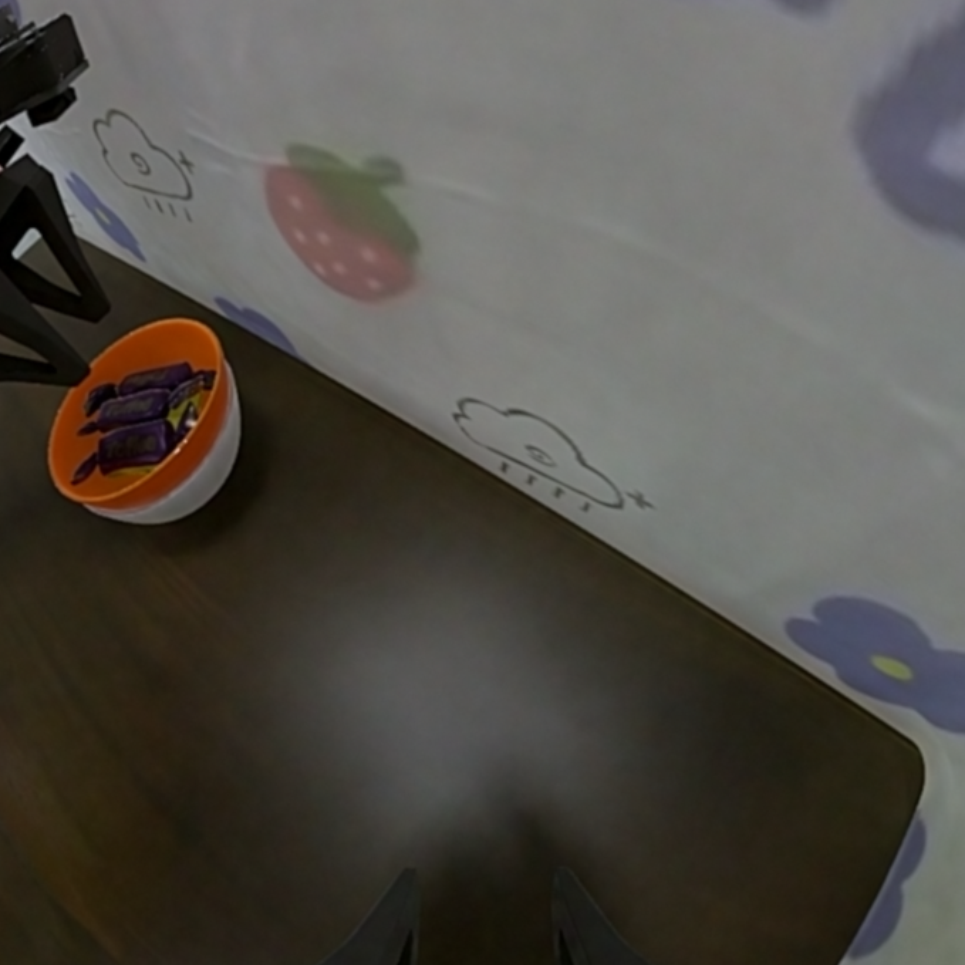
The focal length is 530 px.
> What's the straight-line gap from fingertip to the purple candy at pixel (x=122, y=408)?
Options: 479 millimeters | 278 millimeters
278 millimeters
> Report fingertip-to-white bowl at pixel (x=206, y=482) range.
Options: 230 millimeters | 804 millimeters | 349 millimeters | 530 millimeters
230 millimeters
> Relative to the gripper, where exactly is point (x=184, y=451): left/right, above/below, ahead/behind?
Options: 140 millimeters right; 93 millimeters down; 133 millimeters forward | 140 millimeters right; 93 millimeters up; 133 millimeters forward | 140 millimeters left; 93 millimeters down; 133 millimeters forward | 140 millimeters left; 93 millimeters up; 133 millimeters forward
140 millimeters left; 93 millimeters up; 133 millimeters forward
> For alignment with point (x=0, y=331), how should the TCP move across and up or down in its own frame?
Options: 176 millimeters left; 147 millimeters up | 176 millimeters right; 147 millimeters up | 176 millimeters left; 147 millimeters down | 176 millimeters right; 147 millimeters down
176 millimeters left; 147 millimeters up
